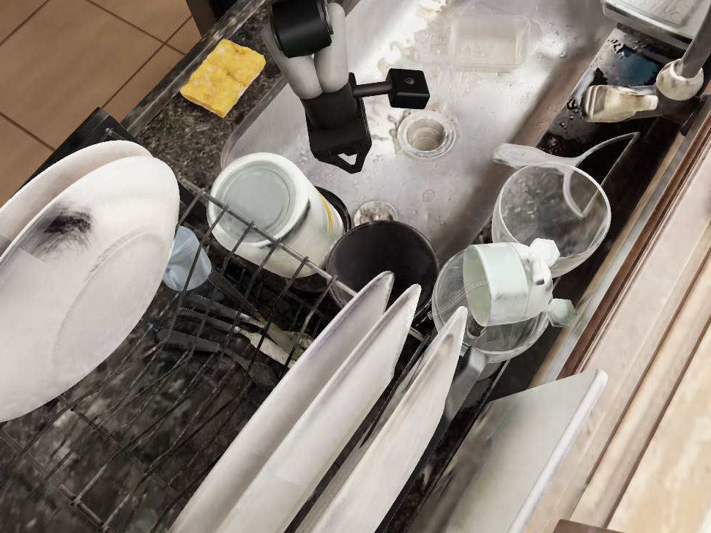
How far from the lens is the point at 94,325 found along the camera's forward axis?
1.260 ft

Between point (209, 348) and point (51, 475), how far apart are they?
0.799 feet

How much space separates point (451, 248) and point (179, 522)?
62.4 centimetres

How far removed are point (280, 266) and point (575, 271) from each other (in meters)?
0.310

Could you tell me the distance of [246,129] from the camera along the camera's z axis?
0.754 m

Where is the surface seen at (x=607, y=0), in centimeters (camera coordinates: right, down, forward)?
(33.6, -35.5, 73.5)

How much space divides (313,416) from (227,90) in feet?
2.038

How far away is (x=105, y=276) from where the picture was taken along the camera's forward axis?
0.361 metres

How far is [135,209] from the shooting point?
0.360 meters

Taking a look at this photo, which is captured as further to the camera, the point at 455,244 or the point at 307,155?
the point at 307,155

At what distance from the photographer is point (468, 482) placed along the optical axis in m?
0.401

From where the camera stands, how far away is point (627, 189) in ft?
1.988

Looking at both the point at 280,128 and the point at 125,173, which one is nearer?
the point at 125,173

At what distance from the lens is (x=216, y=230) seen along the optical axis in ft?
1.496

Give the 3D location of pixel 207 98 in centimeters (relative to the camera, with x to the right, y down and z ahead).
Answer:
(-19.7, -22.4, 73.4)

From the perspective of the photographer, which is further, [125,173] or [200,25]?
[200,25]

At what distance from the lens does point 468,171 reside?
2.735 feet
